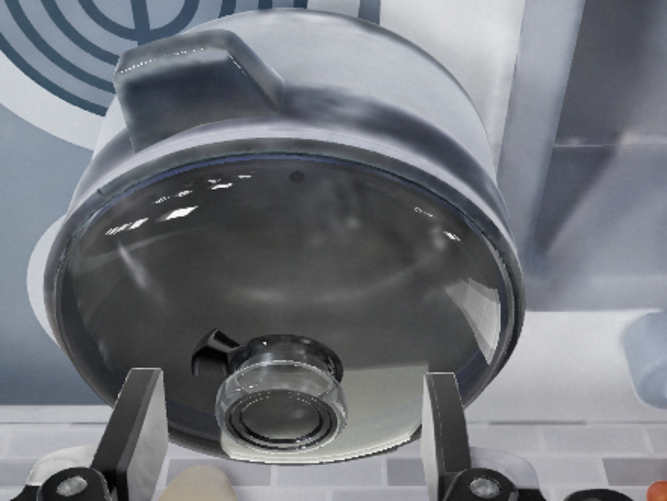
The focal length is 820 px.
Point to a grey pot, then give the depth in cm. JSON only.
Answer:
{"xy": [325, 47], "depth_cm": 19.8}

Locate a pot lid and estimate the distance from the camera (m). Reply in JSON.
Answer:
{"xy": [333, 261], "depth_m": 0.177}

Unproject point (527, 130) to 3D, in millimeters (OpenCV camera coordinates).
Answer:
(58, -36, 241)

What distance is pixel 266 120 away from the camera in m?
0.174

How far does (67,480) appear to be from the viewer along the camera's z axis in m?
0.145

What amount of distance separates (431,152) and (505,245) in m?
0.029

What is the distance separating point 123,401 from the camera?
174 millimetres

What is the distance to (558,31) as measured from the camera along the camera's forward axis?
21.7cm

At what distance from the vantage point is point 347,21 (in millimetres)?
209

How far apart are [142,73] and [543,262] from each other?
0.580 feet

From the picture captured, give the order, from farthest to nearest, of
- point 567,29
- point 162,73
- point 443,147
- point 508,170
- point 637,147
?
point 637,147
point 508,170
point 567,29
point 443,147
point 162,73

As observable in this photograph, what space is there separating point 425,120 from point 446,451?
0.076m

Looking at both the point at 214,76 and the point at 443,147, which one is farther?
the point at 443,147

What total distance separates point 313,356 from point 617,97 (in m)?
0.191

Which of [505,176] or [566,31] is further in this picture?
[505,176]

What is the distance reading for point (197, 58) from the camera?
164 mm

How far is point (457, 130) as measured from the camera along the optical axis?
204 mm

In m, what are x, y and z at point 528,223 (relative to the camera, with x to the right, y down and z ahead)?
(0.064, -0.009, 0.268)

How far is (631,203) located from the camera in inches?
12.34
